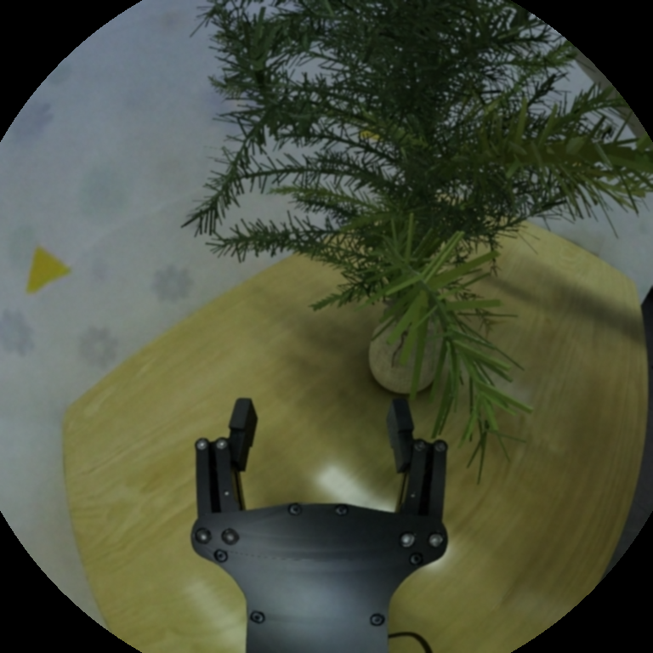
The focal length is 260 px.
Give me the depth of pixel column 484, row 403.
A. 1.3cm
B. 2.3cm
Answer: B.
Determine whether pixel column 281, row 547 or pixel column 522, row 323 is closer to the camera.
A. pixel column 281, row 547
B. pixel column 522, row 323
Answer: A.
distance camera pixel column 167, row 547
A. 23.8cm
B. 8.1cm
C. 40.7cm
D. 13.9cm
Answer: D.
